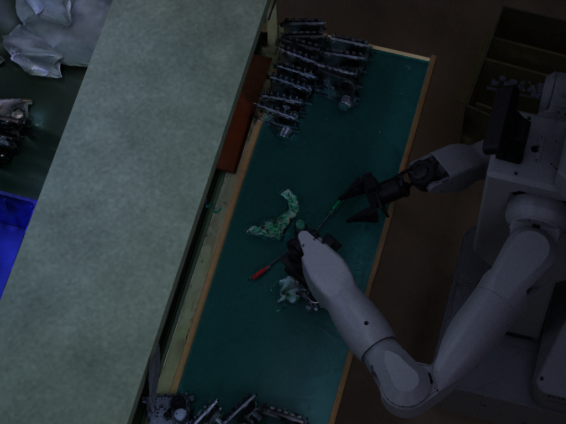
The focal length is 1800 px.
- the green patterned cloth located at (288,216) distance from viewpoint: 4.54 meters.
- farther from lens, the metal mechanism located at (329,84) or pixel (417,373): The metal mechanism located at (329,84).
- depth at pixel (257,159): 4.63 meters.
